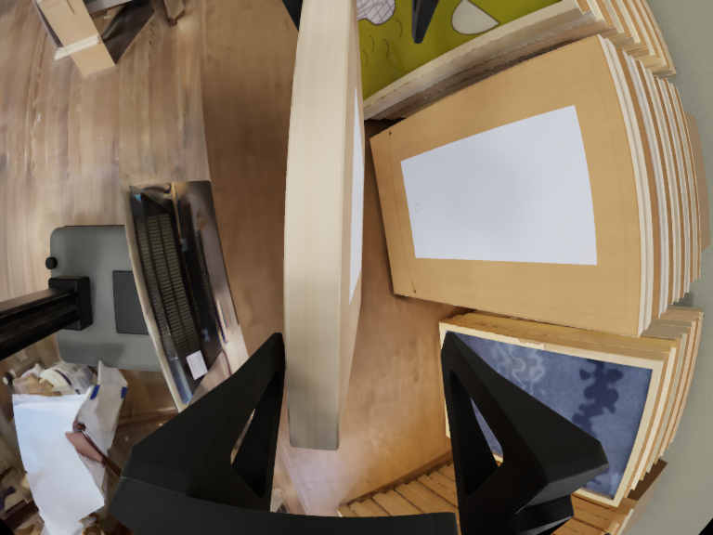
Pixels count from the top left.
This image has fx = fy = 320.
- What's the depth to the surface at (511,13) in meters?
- 0.184 metres
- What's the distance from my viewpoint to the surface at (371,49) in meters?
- 0.318 metres
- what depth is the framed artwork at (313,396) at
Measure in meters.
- 0.109 metres
